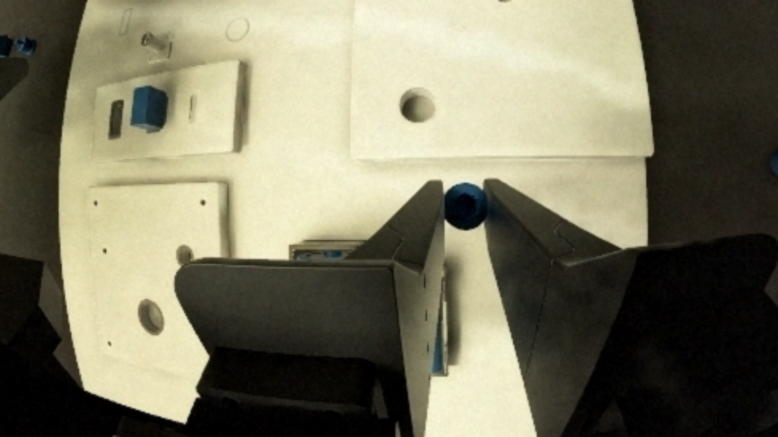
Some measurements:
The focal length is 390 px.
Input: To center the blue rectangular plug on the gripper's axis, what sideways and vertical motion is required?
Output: left by 15.9 centimetres, up by 2.3 centimetres
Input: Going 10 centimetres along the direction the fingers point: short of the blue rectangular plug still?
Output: no
